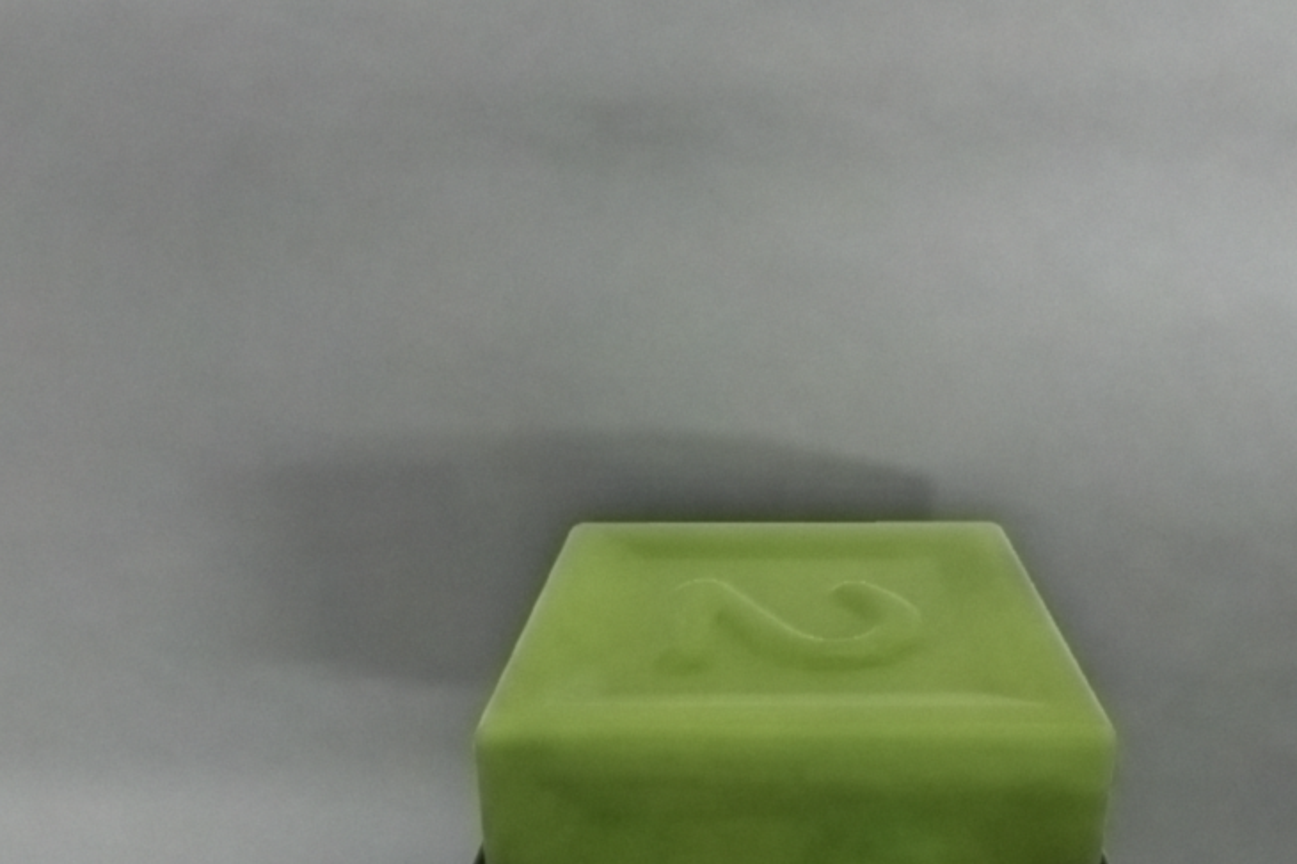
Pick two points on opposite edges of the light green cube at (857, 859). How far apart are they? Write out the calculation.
True span ≈ 5.3 cm
Edges: (485, 862), (1101, 858)
Span in the image = √((1101 - 485)² + (862 - 858)²) = 616 px
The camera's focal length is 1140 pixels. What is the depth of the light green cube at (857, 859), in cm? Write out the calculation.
Depth = focal length · true span / span in the image = 1140 · 5.3 / 616 = 9.8 cm
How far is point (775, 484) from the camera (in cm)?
15.9
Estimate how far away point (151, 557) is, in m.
0.16
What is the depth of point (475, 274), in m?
0.15
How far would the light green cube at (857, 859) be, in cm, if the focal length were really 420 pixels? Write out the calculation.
Depth = focal length · true span / span in the image = 420 · 5.3 / 616 = 3.6 cm
